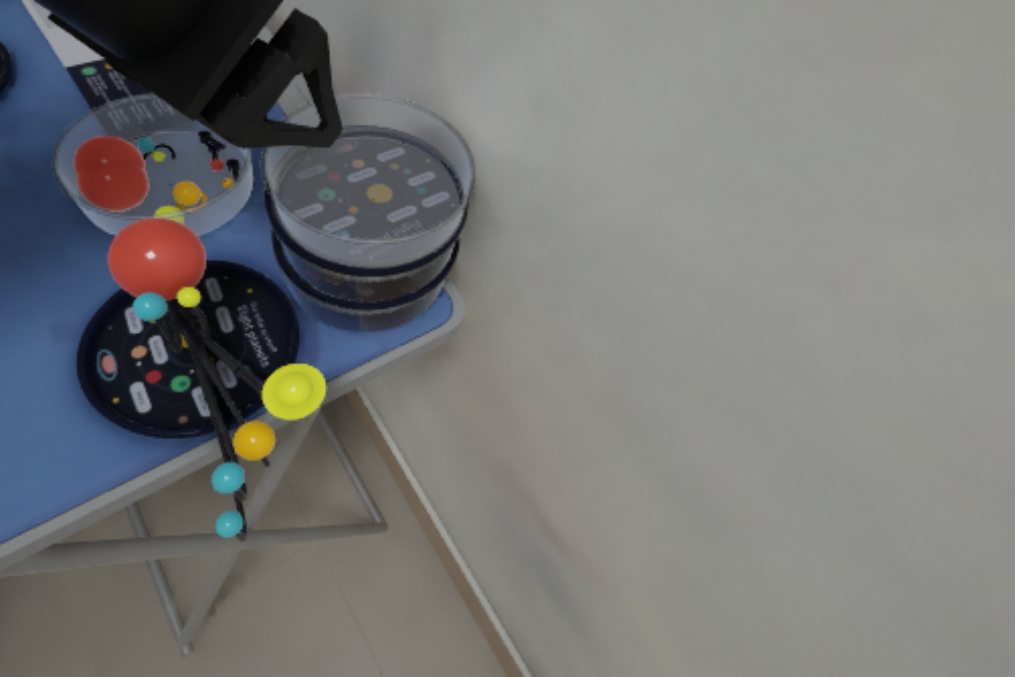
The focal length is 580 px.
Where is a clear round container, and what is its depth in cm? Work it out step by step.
Pixel: (334, 221)
Edge pixels: (293, 242), (450, 125)
Apparent size = sqrt((450 - 293)**2 + (242 - 125)**2) = 196 px
Physical size ~ 12.6 cm
Distance from the camera = focal length * physical size / apparent size = 580 * 12.6 / 196 = 37.3 cm
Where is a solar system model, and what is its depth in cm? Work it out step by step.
Pixel: (191, 332)
Edge pixels: (150, 436), (254, 269)
Apparent size = sqrt((254 - 150)**2 + (436 - 269)**2) = 197 px
Physical size ~ 12.3 cm
Distance from the camera = focal length * physical size / apparent size = 580 * 12.3 / 197 = 36.2 cm
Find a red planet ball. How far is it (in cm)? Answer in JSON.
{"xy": [104, 186], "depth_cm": 39.4}
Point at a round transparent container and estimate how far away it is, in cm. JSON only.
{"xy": [377, 316], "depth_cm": 38.7}
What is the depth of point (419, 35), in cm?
37.6
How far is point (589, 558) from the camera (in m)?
0.493
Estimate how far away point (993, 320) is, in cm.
17.0
